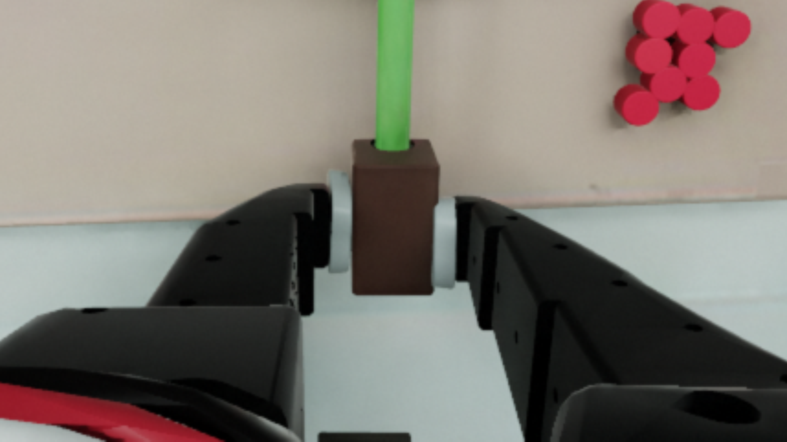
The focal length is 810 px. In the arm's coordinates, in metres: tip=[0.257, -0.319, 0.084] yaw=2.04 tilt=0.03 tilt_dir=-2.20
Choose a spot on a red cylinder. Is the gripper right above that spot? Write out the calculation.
Red cylinder: pixel (696, 32)
Spot straight below the gripper: (323, 155)
Offset right in the picture: about 0.058 m
Offset up in the picture: about 0.022 m
Picture right, in the arm's axes = (cos(yaw), sin(yaw)) = (cos(2.04), sin(2.04)) = (-0.452, 0.892)
Picture up, in the arm's axes = (-sin(yaw), cos(yaw)) = (-0.892, -0.452)
Move = offset right * picture right + offset up * picture up = 0.058 * (-0.452, 0.892) + 0.022 * (-0.892, -0.452) = (-0.046, 0.042) m
Target = tip + move = (0.257, -0.319) + (-0.046, 0.042) = (0.211, -0.277) m
Distance to move = sqrt((-0.046)^2 + 0.042^2) = 0.062 m
Lined up (within 0.02 m)? 0.062 >= 0.02, so no
